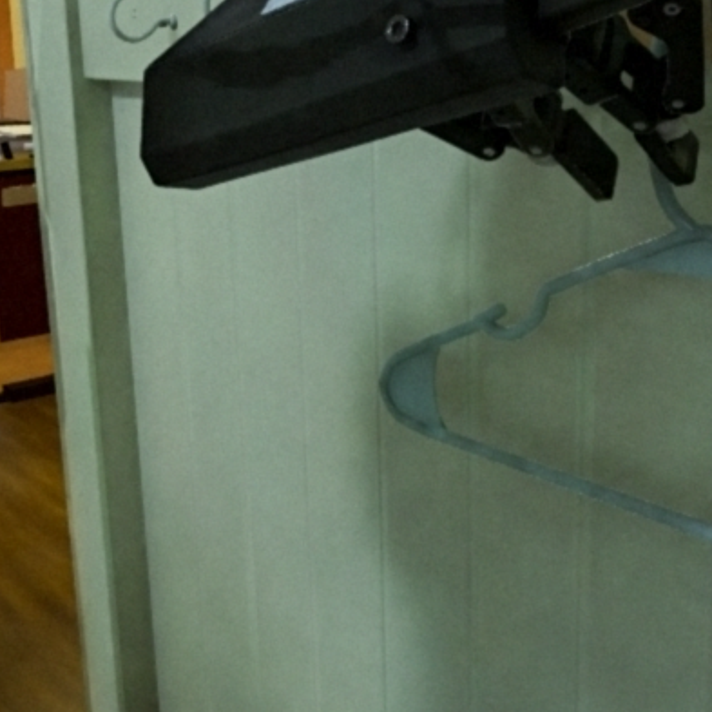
Input: I'm wondering how far the light blue clothes hanger @ (397, 377) is from pixel (316, 640).
Output: 29.7 cm
Input: I'd like to know the distance between pixel (471, 198) and pixel (44, 185).
Output: 50.8 cm
Input: dist pixel (216, 303) to pixel (140, 435)?
Output: 20.9 cm
Input: So how far away from us is pixel (44, 185) in this picture?
Output: 98.5 cm
Input: Looking at this photo, would you say pixel (437, 625) is nearer to the camera than the light blue clothes hanger @ (397, 377)?
Output: no
Input: Find the distance between pixel (140, 435) and the camera.
Output: 101.3 cm
Input: If you measured straight from pixel (437, 625) to pixel (700, 620) with a ruler, what would you get?
Output: 21.0 cm
Input: Which is nearer to us in this shot, pixel (316, 640) or pixel (700, 620)?
Output: pixel (700, 620)
